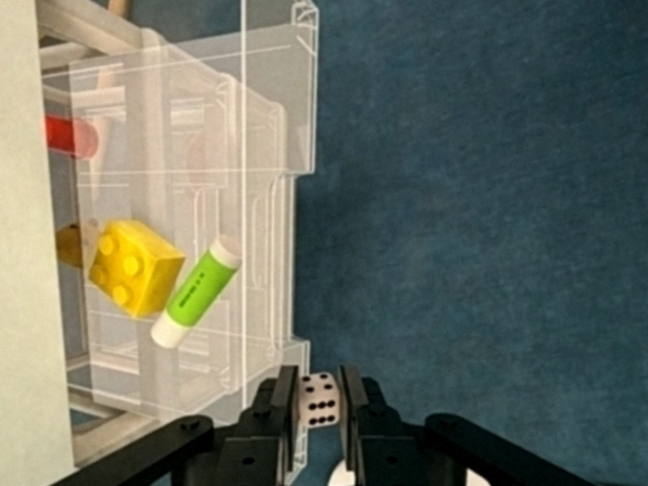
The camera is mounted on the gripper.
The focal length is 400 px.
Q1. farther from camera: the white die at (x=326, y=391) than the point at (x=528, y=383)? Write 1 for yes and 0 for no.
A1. 0

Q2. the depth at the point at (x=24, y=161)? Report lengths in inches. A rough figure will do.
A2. The camera is 6 inches from the point at (x=24, y=161).

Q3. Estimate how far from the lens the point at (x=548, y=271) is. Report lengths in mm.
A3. Estimated at 259 millimetres.

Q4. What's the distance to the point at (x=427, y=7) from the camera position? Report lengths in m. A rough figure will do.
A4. It's about 0.29 metres away.

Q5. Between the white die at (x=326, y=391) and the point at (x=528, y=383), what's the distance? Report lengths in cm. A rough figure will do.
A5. Around 19 centimetres, point to point.

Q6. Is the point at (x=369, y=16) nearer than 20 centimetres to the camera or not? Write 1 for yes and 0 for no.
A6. 0

